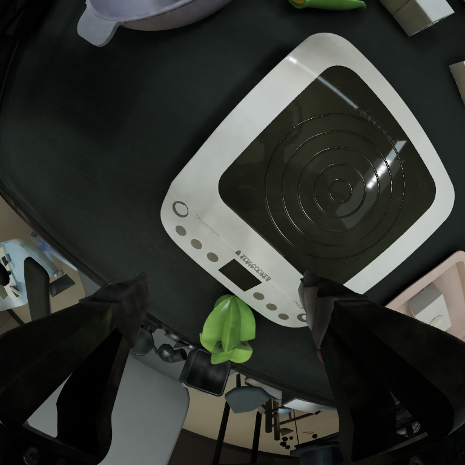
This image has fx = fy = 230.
Up or down, and how much, to bring the fingers in line with point (216, 204) in the wrist camera picture?
-> up: 0.8 centimetres
how much do we translate the arm in the plane perpendicular to the gripper's axis to target the white toy stove at (322, 129)
a. right: 5.4 centimetres, up: 5.7 centimetres b. right: 5.4 centimetres, down: 5.7 centimetres c. left: 5.4 centimetres, up: 5.7 centimetres d. left: 5.4 centimetres, down: 5.7 centimetres
-> a.
Say the move that gets the fingers lined up with the light green produce at (229, 313).
a. right: 0.1 centimetres, down: 8.1 centimetres b. right: 0.1 centimetres, up: 8.1 centimetres
-> a.
Give the end-effector-frame move to point (289, 341), all three parts.
a. right: 6.5 centimetres, down: 15.1 centimetres, forward: 6.3 centimetres b. left: 6.5 centimetres, down: 15.1 centimetres, forward: 6.3 centimetres c. left: 6.5 centimetres, up: 15.1 centimetres, forward: 6.3 centimetres d. right: 6.5 centimetres, up: 15.1 centimetres, forward: 6.3 centimetres
-> a.
